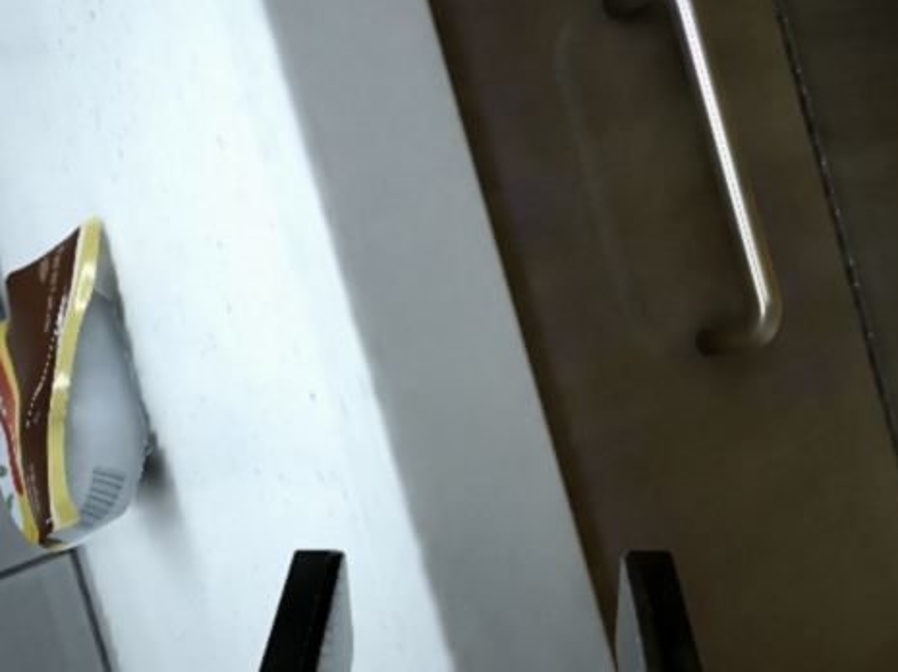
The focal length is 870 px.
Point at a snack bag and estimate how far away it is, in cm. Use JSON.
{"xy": [43, 385], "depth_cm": 31.4}
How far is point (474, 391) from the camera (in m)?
0.17
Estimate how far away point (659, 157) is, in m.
0.26
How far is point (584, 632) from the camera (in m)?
0.18
